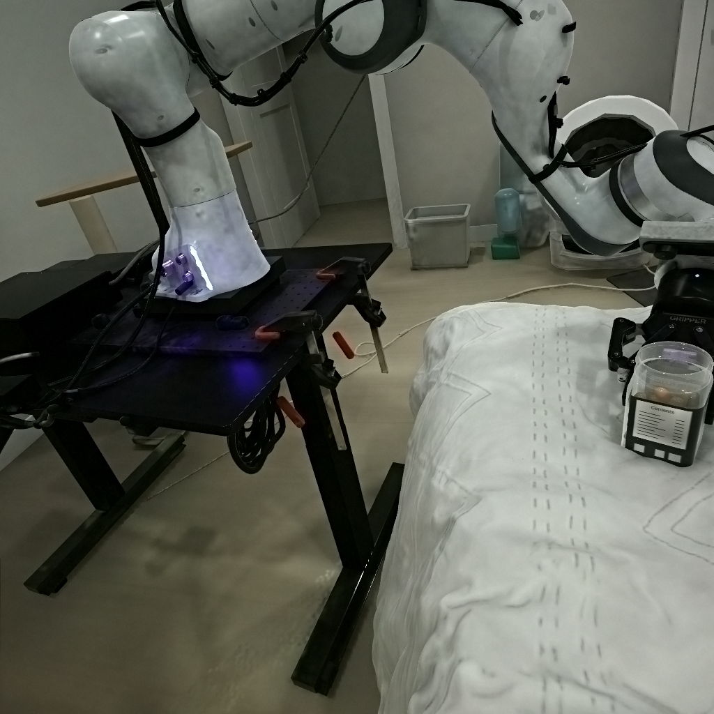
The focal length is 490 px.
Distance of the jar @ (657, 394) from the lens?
Somewhere near 47.0 cm.

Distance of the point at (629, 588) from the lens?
Somewhere near 38.8 cm.

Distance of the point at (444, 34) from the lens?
Somewhere near 55.2 cm.

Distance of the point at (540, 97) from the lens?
Somewhere near 56.4 cm.

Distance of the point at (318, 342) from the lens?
Somewhere near 89.7 cm.

